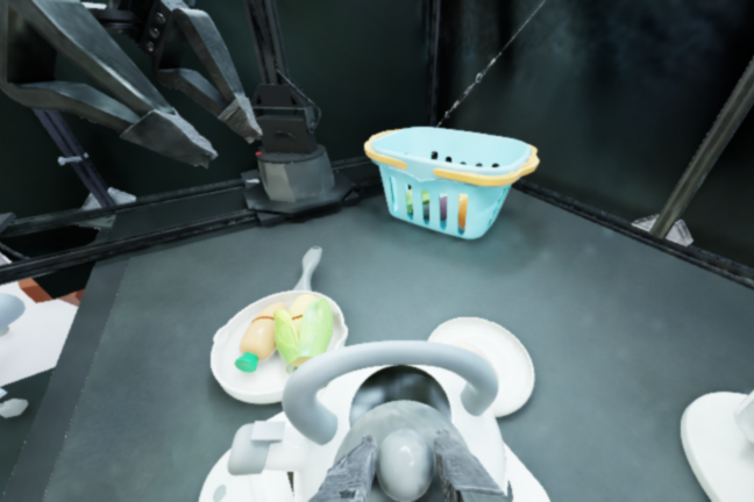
How far would my fingertips travel in a straight line to get to the light blue basket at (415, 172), in mm? Just the number. 354
